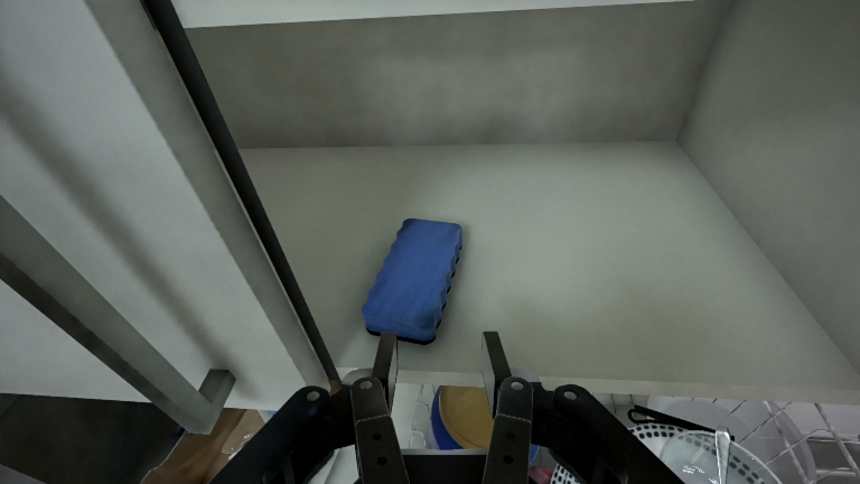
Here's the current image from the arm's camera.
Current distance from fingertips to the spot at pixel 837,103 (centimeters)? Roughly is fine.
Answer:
About 30 centimeters.
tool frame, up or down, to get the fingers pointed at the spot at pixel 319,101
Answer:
Up.
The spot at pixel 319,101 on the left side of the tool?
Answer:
Yes.
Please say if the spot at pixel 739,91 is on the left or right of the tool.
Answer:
Right.
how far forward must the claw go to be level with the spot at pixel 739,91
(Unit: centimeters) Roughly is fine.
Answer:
About 19 centimeters.
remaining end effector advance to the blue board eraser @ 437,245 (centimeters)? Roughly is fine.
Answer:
About 12 centimeters.
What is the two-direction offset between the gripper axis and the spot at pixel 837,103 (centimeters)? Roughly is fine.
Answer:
Right 26 centimeters, up 12 centimeters.
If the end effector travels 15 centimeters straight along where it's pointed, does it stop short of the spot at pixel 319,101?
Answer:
Yes.
